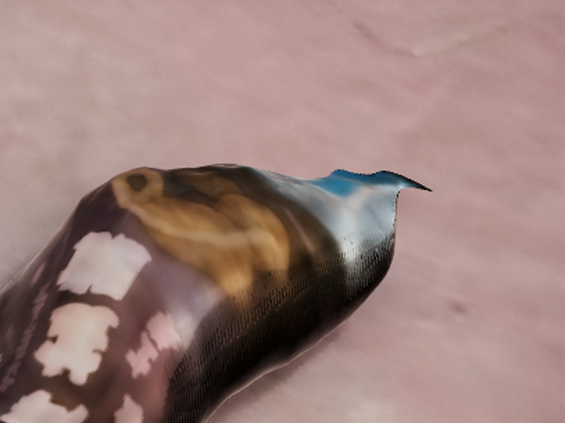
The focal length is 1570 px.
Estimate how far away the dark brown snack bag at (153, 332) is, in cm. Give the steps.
Real size ≈ 7.0 cm
Edge pixels: (56, 230), (222, 404)
Size in the image = √((222 - 56)² + (404 - 230)²) = 240 px
Distance = focal length · real size / size in the image = 1570 · 7.0 / 240 = 45.8 cm
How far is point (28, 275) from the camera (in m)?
0.461
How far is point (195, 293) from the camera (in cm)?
44.4
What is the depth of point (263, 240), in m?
0.464
